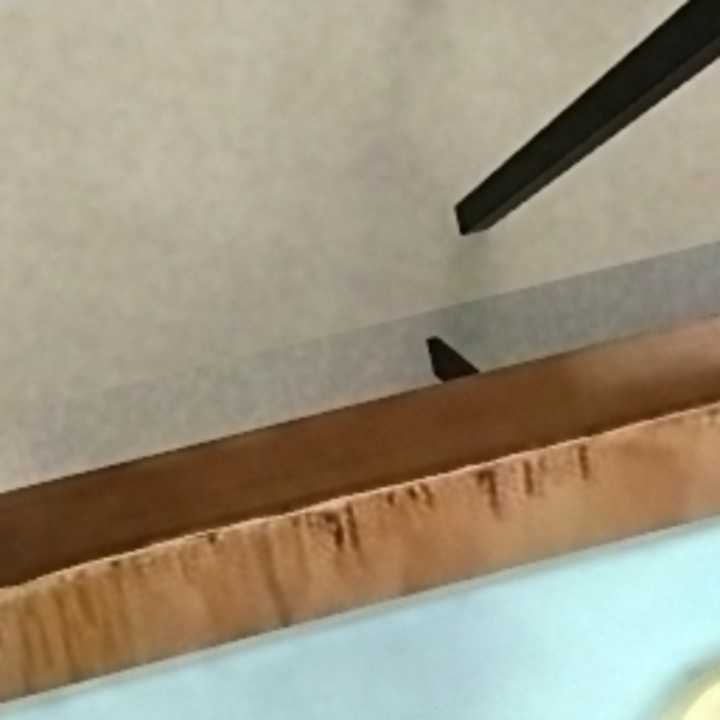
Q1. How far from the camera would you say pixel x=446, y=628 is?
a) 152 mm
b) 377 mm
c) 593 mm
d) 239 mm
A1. a) 152 mm

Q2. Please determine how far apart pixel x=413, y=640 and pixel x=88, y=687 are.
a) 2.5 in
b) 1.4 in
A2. a) 2.5 in

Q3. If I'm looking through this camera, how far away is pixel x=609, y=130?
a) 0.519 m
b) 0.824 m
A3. b) 0.824 m

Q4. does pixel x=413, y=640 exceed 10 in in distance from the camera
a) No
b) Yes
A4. a) No

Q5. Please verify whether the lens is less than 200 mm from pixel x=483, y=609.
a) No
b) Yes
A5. b) Yes

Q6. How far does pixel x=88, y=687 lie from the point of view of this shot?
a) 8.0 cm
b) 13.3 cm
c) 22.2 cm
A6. b) 13.3 cm

